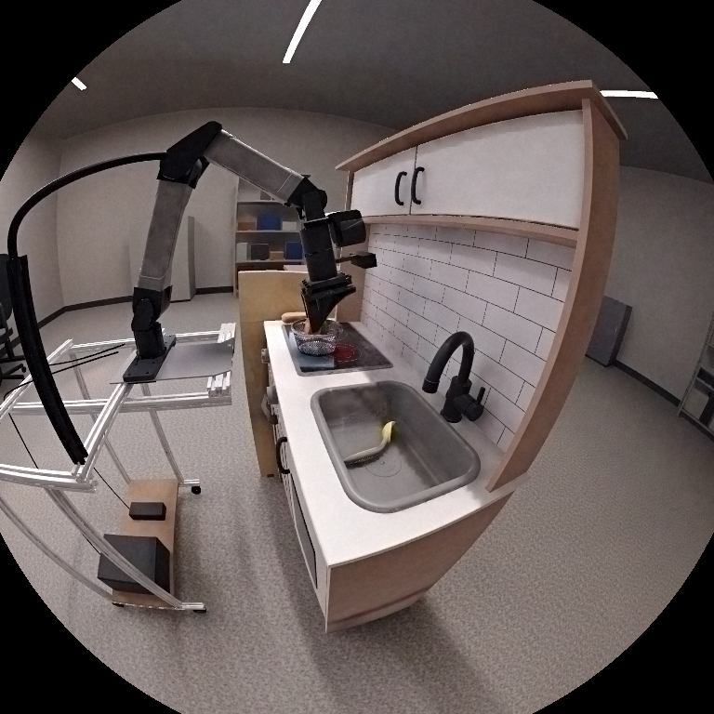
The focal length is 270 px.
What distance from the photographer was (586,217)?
0.145 meters

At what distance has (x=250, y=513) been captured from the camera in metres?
0.854

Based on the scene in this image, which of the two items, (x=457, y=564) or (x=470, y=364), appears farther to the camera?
(x=457, y=564)

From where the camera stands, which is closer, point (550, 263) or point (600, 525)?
point (550, 263)

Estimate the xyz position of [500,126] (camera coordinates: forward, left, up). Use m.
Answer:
(0.203, -0.164, 0.262)

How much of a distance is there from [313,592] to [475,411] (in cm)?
76.0

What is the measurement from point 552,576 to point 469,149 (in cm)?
128.3

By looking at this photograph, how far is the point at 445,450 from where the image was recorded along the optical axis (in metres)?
0.371

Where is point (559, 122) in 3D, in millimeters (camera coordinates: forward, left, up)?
(139, -192, 223)

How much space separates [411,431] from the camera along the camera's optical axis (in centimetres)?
45.0

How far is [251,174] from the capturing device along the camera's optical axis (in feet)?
1.220

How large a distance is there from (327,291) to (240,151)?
0.310 meters

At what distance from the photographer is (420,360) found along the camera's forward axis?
0.529m

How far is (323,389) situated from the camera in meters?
0.440

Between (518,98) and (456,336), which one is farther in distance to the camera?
(456,336)

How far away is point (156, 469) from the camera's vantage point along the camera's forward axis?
36.30 inches

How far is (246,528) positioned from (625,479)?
6.677 ft
